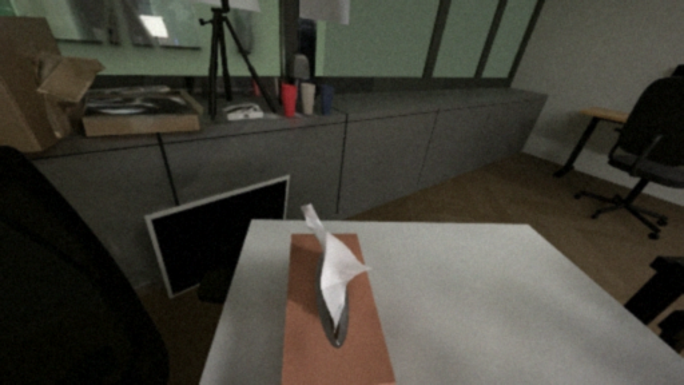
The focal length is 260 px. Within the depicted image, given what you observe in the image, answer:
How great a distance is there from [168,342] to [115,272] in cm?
85.4

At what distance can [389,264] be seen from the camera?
0.57 metres

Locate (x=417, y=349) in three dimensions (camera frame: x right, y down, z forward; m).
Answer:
(0.122, 0.254, 0.418)

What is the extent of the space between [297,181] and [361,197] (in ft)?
1.92

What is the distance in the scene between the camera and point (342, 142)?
1.51 metres

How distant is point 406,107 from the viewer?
173.4 centimetres

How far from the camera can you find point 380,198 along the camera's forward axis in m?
2.02

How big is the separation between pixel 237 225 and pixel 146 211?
354 mm

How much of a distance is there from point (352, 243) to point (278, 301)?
6.83 inches

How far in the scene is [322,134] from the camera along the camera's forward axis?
1392 mm

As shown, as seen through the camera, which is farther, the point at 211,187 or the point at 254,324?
the point at 211,187

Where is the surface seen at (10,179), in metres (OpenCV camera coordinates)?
(-0.404, -0.015, 0.315)

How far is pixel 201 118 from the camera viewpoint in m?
1.12

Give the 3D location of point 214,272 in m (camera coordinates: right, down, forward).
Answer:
(-0.293, 0.183, 0.593)

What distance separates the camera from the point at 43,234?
326 millimetres

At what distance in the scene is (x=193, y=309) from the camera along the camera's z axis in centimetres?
117.3

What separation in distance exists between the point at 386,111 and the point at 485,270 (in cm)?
122.9

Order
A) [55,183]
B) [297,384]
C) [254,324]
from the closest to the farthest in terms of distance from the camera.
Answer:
[297,384]
[254,324]
[55,183]

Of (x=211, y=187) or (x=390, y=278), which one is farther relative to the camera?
(x=211, y=187)

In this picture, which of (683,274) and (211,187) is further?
(211,187)

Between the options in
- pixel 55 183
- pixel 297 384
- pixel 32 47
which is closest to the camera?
pixel 297 384

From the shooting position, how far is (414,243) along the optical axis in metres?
0.64

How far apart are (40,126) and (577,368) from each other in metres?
1.36
